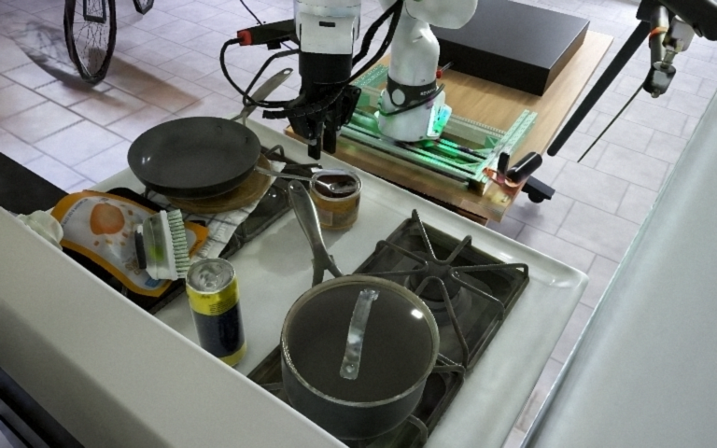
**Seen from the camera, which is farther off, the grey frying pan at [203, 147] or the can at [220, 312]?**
It would be the grey frying pan.

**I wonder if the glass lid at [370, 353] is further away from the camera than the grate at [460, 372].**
Nope.

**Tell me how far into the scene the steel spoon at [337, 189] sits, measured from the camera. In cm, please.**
It's about 88.4 centimeters away.

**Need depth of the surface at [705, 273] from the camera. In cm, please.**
Around 16.0 centimeters.

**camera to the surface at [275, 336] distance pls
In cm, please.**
Somewhere near 72.4 centimeters.

